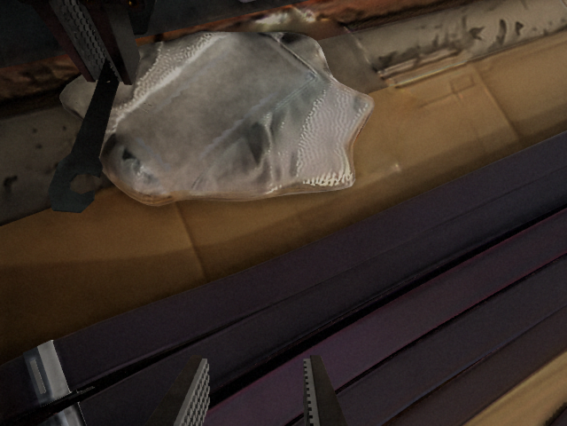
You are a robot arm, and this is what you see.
How far back from the lens is the flat grey strip near 69,167, in centimetres? A rough figure will do. Tell me briefly.
=> I'd say 21 centimeters.
Find the distance between the spot at pixel 419,374 and the camera. In centimetres, please. A rough figure will do. Tell me briefly.
=> About 30 centimeters.
what is distance of the spot at pixel 152,46 to the camera
In centimetres, please. A rough figure will do. Tell me briefly.
=> The spot at pixel 152,46 sits about 35 centimeters away.
how far apart the spot at pixel 245,163 and the crumpled white sheet near 236,106
In centimetres, please. A rough figure will do. Tell me briefly.
=> Around 6 centimeters, point to point.
